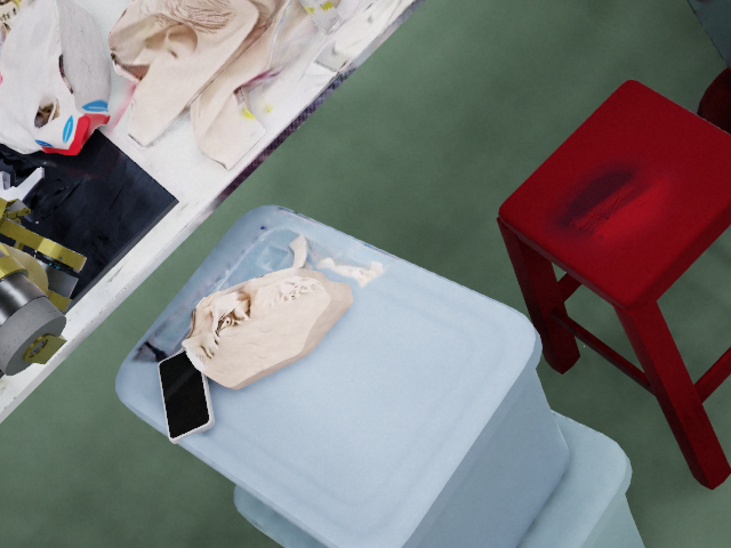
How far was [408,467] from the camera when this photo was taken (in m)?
2.255

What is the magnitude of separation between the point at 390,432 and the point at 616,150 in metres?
0.632

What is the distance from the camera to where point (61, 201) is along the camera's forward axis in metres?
2.614

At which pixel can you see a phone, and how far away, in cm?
[193, 395], 245.6 cm

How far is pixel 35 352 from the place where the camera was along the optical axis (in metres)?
1.956

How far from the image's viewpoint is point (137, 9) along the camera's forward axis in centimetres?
270.7

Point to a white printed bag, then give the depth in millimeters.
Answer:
(48, 48), 2688 millimeters

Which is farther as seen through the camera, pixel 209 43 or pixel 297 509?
pixel 209 43

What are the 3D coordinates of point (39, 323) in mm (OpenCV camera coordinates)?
(-361, 55, 1905)

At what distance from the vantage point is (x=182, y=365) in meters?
2.496

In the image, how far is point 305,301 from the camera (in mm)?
2429

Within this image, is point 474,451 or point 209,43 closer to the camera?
point 474,451

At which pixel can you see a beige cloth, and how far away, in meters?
(288, 321), 2.425 meters

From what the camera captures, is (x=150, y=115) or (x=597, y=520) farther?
(x=150, y=115)

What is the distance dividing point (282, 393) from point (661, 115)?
29.04 inches

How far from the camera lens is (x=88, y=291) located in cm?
249.6

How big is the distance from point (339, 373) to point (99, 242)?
42.2cm

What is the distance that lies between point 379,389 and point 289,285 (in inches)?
8.27

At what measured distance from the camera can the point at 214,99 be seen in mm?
2566

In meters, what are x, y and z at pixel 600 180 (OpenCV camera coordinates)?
(0.357, -0.141, 2.625)
